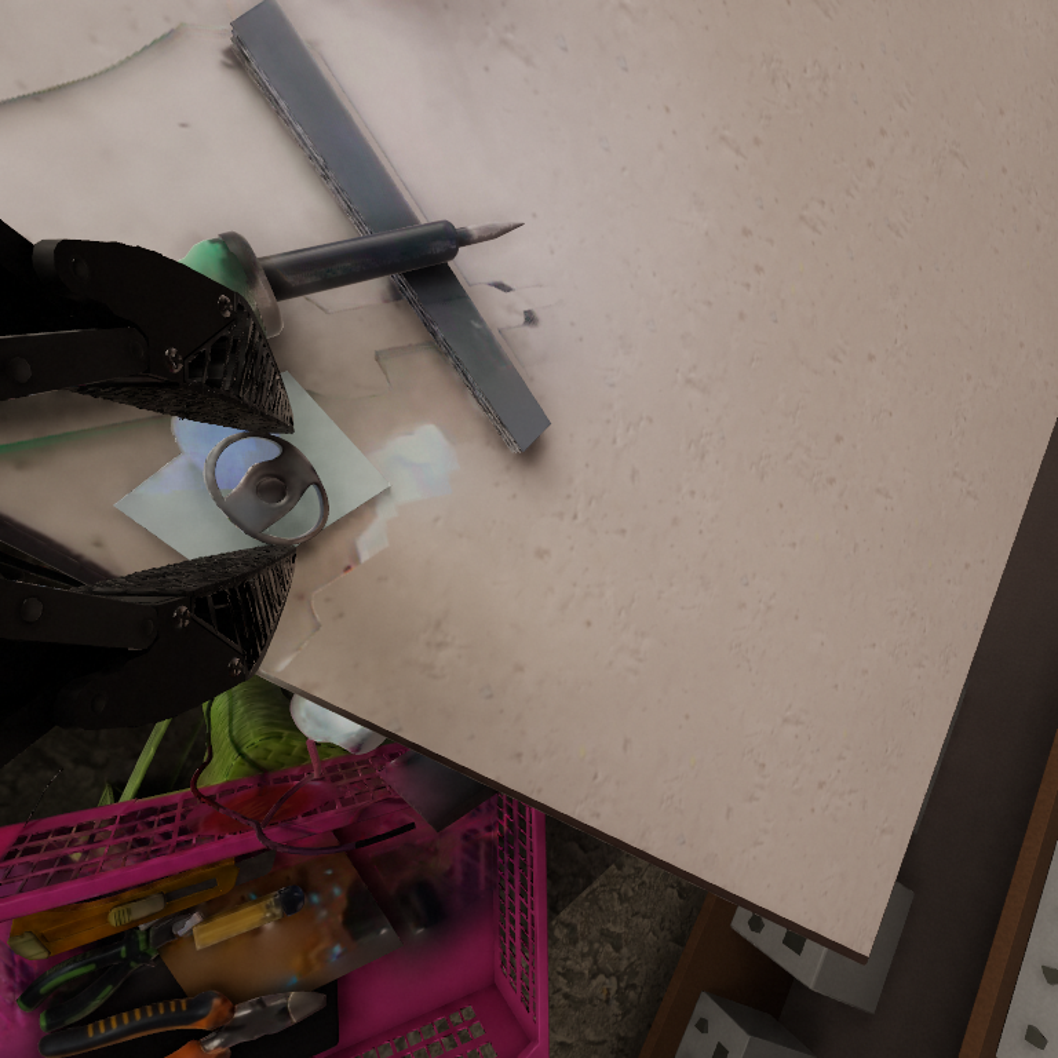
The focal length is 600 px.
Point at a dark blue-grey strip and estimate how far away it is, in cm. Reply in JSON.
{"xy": [323, 135], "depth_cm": 20.6}
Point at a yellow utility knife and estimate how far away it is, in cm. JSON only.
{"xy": [128, 912], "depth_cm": 44.2}
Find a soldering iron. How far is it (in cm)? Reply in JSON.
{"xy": [230, 247], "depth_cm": 17.7}
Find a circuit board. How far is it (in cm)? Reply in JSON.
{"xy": [272, 960], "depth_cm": 49.9}
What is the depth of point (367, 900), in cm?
53.3
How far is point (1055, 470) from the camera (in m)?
1.545
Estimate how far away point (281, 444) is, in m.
0.189
